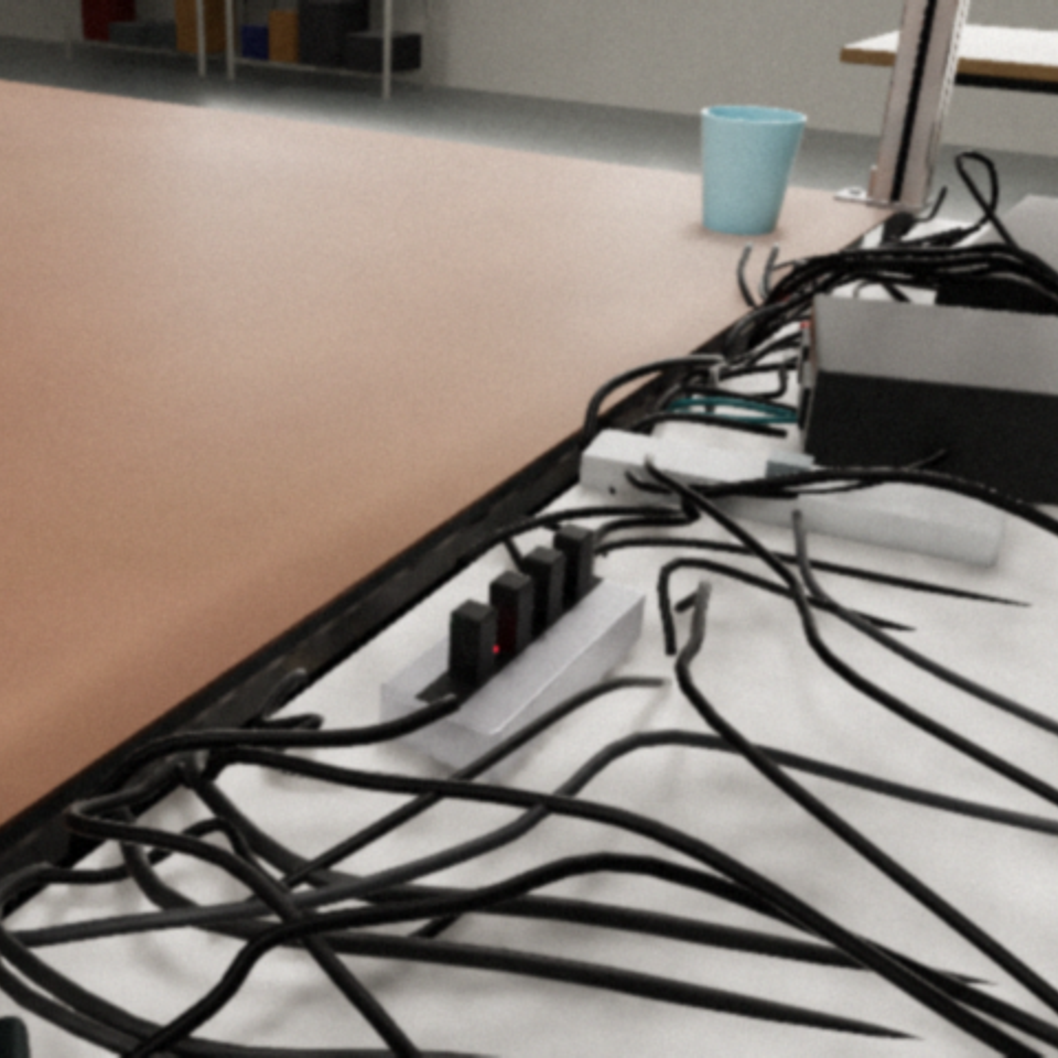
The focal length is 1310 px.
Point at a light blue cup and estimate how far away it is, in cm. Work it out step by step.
Position in the image: (757, 181)
Endpoints: (701, 170), (790, 170)
Span in the image = 790 - 701 = 89 px
Actual span: about 6.4 cm
Depth = focal length * actual span / span in the image = 1310 * 6.4 / 89 = 94.2 cm
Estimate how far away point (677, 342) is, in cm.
73.6
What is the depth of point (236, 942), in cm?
31.9
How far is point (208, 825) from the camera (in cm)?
34.0
